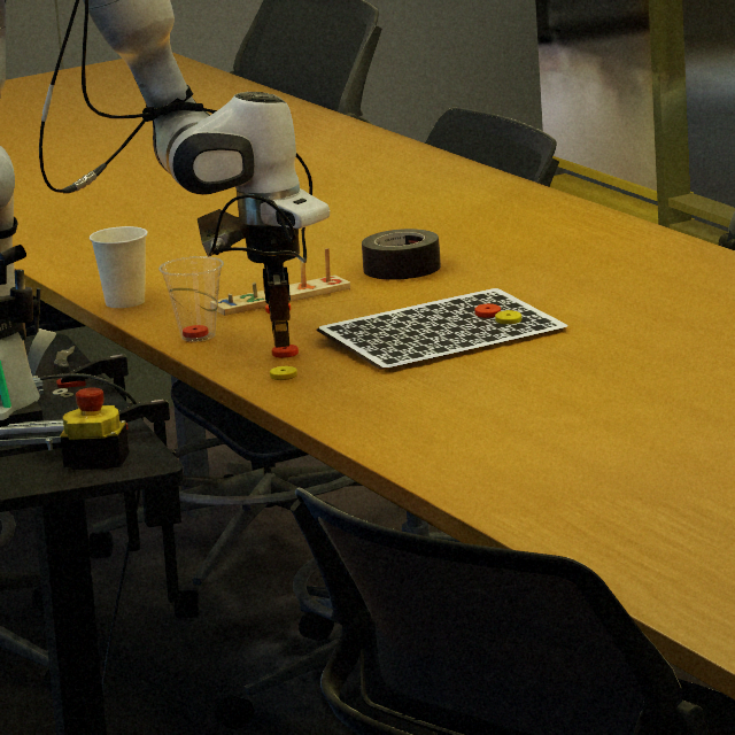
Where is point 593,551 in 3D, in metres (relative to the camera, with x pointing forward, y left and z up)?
(3.378, -0.258, -0.211)

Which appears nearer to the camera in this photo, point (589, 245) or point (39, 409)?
point (39, 409)

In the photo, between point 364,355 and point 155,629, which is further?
point 155,629

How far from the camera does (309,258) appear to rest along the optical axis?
15.317ft

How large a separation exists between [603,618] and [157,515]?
1.33 metres

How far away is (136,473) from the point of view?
391.1cm

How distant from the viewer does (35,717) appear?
18.090 feet

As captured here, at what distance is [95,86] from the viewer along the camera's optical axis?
6057mm

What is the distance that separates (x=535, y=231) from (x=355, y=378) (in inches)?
29.91

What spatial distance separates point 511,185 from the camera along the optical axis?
502.1cm

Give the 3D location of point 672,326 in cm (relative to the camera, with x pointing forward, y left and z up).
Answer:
(418.2, -43.2, 5.8)

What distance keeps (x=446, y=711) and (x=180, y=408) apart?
2.25 meters

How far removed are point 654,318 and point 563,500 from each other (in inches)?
29.07

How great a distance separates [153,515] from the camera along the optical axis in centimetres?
410.1

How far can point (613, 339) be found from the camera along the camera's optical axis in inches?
163.21

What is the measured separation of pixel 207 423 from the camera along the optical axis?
17.171 ft

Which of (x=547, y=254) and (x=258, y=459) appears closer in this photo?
(x=547, y=254)
